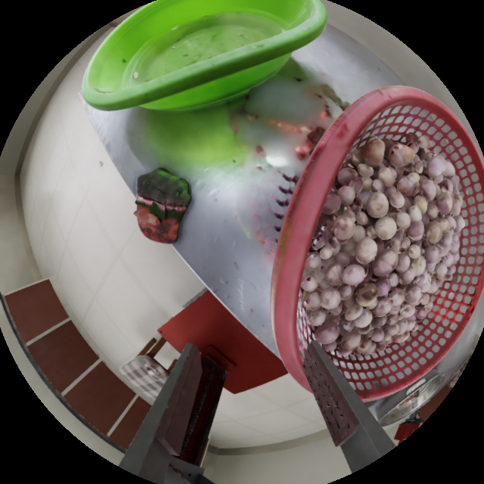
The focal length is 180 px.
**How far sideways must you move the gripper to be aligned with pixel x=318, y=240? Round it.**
Right by 7 centimeters.

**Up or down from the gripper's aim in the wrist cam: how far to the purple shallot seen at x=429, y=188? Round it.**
Up by 11 centimeters.

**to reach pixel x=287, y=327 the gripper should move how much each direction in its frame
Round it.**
Right by 3 centimeters / up by 0 centimeters / forward by 3 centimeters.

